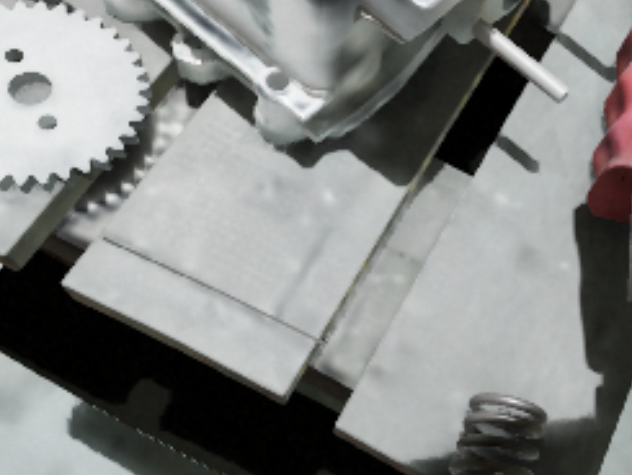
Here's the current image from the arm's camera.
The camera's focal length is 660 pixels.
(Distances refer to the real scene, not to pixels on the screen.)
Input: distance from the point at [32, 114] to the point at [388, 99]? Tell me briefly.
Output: It comes to 11.0 cm.
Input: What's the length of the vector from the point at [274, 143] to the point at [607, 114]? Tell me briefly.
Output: Best guess: 11.8 cm.
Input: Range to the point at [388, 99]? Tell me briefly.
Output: The camera is 23.6 cm from the point at [388, 99].
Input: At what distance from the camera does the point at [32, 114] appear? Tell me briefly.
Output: The camera is 22.4 cm from the point at [32, 114].
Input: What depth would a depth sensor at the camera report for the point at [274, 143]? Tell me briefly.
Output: 22.7 cm.
